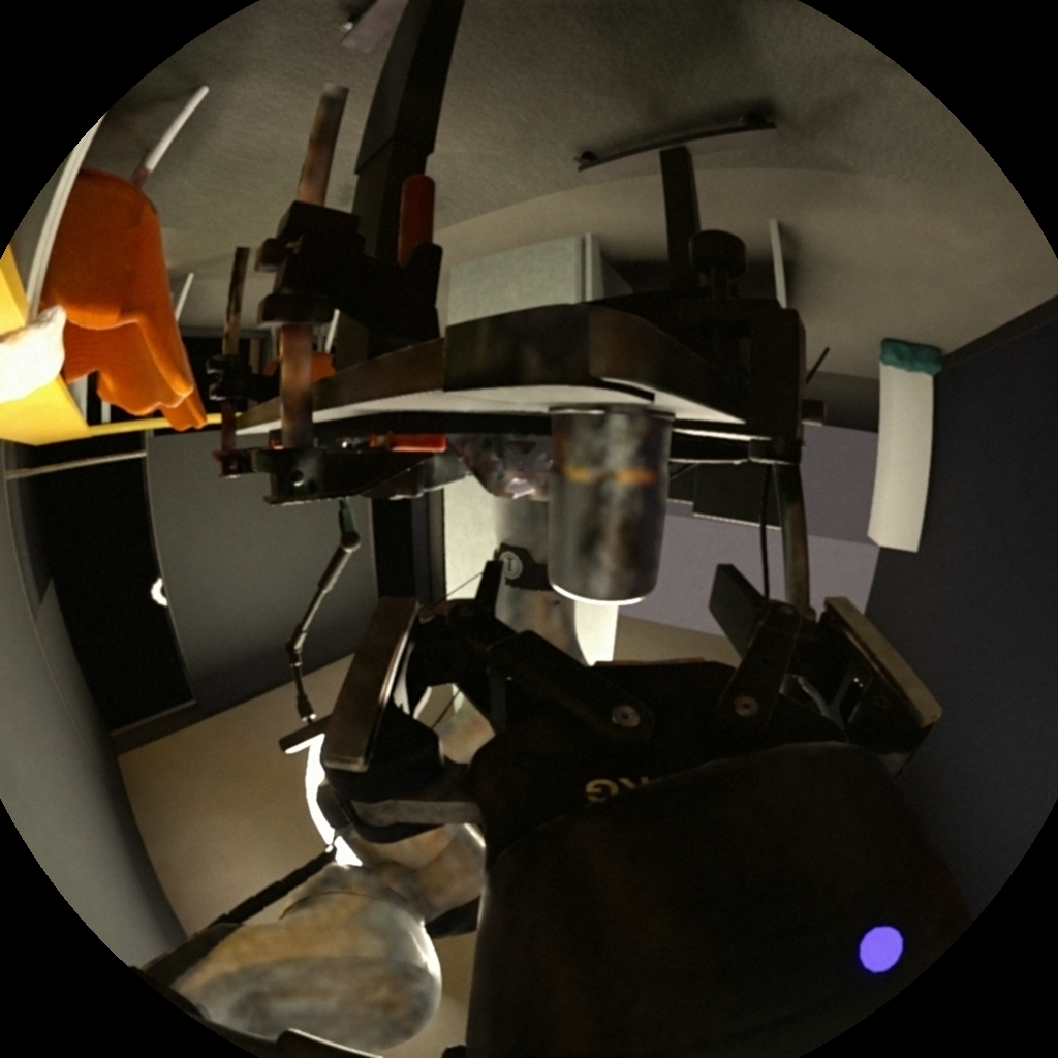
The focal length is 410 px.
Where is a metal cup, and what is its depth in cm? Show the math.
Position in the image: (592, 452)
Opposite edges: (611, 406), (611, 604)
Apparent span = 604 - 406 = 198 px
Actual span ≈ 8.2 cm
Distance from the camera = focal length · actual span / apparent span = 410 · 8.2 / 198 = 17.0 cm
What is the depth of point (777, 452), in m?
0.18
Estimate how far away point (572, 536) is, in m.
0.17
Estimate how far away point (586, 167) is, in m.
0.87
